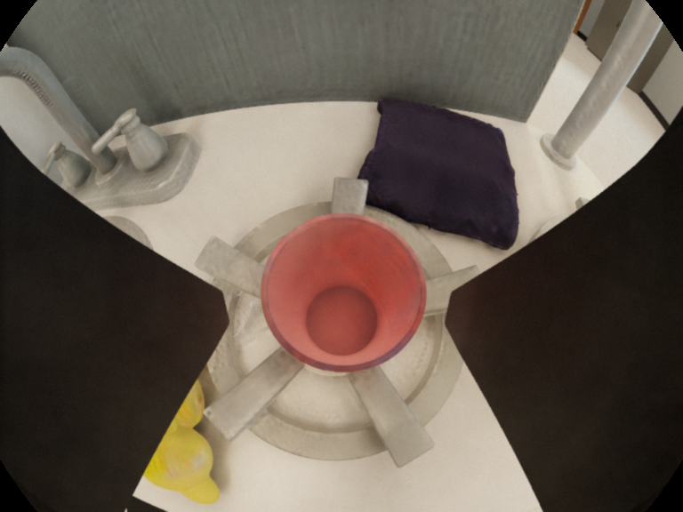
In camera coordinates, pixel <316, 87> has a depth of 18.9cm.
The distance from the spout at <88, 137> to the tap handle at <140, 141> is 5.0cm.
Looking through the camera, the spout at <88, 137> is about 12.2cm away.
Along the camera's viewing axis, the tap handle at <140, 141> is 13.6cm out.
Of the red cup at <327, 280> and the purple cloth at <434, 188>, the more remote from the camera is the purple cloth.
